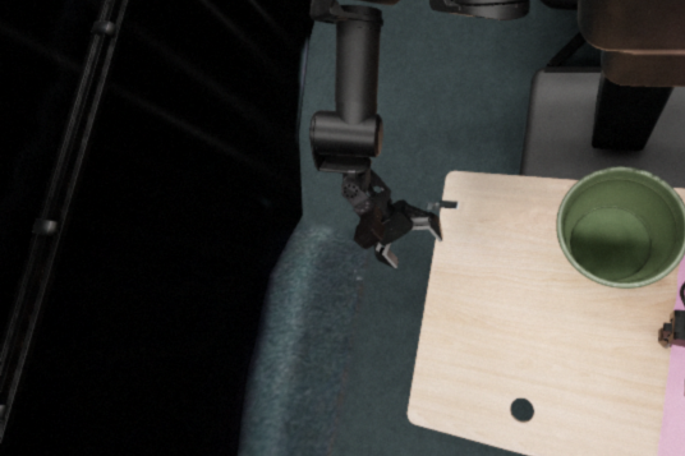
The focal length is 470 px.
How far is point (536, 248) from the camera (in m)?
1.058
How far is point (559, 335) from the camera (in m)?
1.008
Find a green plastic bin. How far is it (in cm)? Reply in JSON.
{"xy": [637, 243], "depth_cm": 99.3}
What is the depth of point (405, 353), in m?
1.733
